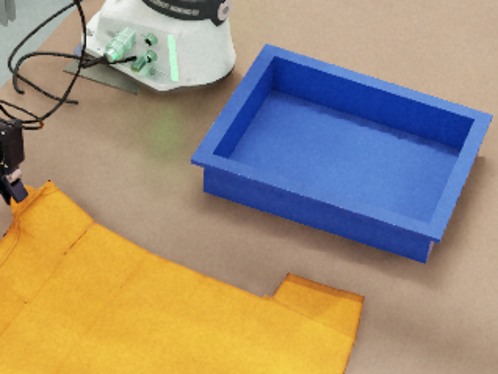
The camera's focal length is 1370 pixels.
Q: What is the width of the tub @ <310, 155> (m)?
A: The true width of the tub @ <310, 155> is 0.35 m.
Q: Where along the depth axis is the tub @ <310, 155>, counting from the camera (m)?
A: The depth of the tub @ <310, 155> is 1.96 m.
